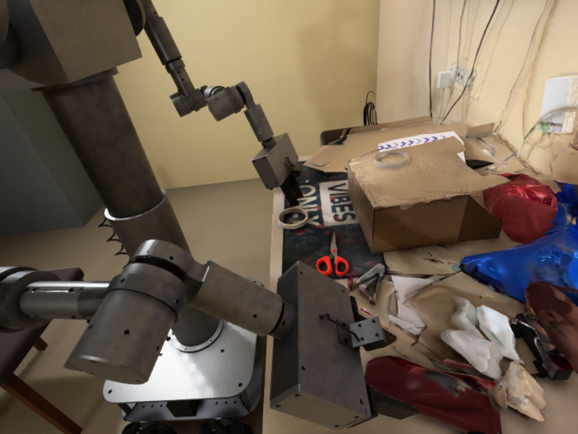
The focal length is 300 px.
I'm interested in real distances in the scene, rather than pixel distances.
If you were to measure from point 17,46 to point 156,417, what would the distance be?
3.551 feet

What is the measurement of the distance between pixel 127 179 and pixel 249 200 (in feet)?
5.568

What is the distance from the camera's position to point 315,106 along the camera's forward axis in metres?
2.350

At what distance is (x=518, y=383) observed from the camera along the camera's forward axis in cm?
39.4

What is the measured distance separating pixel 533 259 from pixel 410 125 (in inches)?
33.52

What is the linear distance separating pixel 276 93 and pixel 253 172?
0.699m

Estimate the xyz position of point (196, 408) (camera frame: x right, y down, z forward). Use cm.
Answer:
(-30.9, 63.5, 100.5)

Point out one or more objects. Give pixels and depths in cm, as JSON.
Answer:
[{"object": "crumpled white scrap", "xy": [488, 366], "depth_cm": 42.1}, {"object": "white tape roll", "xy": [305, 219], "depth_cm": 79.9}, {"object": "crumpled cream paper", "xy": [526, 397], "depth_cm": 38.0}, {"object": "brown cardboard box", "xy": [420, 211], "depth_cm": 61.8}]

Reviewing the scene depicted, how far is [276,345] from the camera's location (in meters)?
0.305

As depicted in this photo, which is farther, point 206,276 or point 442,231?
point 442,231

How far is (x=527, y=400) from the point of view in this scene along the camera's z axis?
374mm

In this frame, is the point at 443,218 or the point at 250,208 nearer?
the point at 443,218

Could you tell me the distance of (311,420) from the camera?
0.278 m

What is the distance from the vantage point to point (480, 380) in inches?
16.23

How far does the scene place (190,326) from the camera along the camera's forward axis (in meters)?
0.987

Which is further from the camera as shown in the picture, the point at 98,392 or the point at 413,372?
the point at 98,392

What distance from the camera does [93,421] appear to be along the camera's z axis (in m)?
1.175

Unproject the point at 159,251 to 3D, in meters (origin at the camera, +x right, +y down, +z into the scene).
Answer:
(-0.105, 0.028, 0.246)
